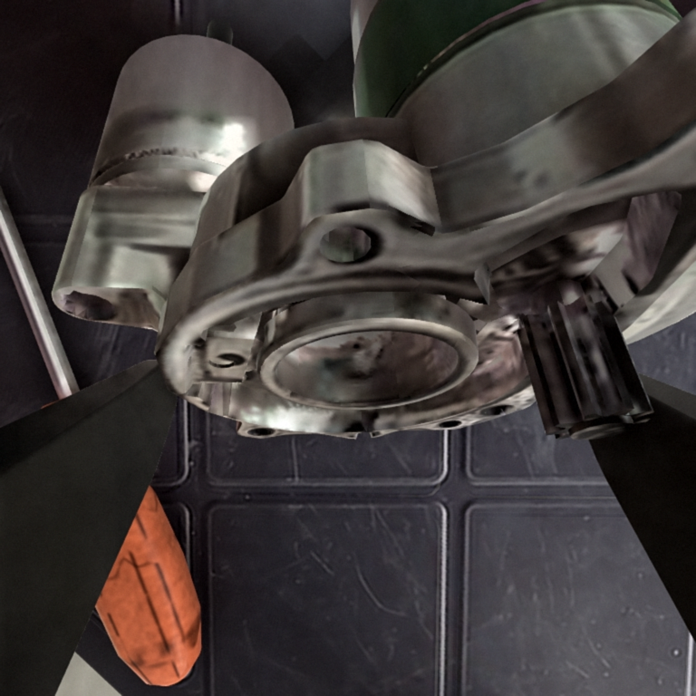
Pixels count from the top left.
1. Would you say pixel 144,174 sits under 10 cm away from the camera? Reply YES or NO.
YES.
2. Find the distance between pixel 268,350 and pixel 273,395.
3.9 cm.
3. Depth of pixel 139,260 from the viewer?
7.6 cm.
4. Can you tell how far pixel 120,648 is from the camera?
15.0 cm.
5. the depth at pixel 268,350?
7.6 cm.
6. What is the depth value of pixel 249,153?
7.3 cm.
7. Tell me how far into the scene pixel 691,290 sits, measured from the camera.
7.4 cm.
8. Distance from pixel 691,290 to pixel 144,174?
10.0 cm.
